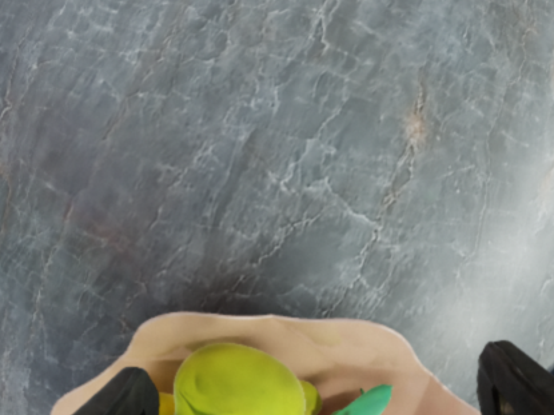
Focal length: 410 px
- the green pear at (244, 390) distance from viewpoint: 165 millimetres
- pixel (442, 56) camera depth: 228 millimetres
- pixel (423, 215) z-depth: 236 millimetres
- pixel (418, 68) depth: 230 millimetres
- pixel (16, 88) camera range: 247 millimetres
